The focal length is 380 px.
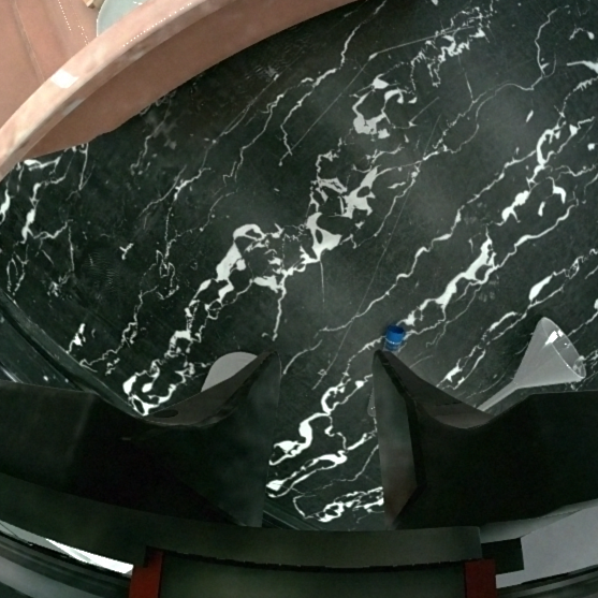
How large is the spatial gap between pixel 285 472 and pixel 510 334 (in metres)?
0.252

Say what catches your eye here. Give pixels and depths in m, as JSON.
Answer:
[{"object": "translucent plastic funnel", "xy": [543, 350], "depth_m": 0.241}]

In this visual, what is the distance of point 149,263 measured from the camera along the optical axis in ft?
0.916

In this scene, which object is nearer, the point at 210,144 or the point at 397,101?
the point at 397,101

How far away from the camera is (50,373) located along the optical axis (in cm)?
33.5

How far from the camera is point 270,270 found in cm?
27.5

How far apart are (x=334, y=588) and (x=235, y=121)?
0.845 ft

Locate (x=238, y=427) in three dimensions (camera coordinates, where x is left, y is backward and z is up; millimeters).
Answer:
(15, -88, -31)

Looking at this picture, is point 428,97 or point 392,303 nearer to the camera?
point 428,97

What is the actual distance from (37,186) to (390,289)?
0.298 metres

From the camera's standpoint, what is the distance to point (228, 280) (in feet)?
0.920

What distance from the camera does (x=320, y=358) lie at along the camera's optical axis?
0.988ft

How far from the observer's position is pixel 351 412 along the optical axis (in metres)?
0.322

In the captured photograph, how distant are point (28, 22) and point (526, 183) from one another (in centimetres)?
37.4

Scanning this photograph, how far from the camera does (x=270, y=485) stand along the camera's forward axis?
1.209 ft

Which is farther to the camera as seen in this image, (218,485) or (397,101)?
(397,101)

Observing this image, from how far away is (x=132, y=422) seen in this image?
0.149 ft

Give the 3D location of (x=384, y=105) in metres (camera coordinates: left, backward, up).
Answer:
(-0.053, -0.224, 0.127)
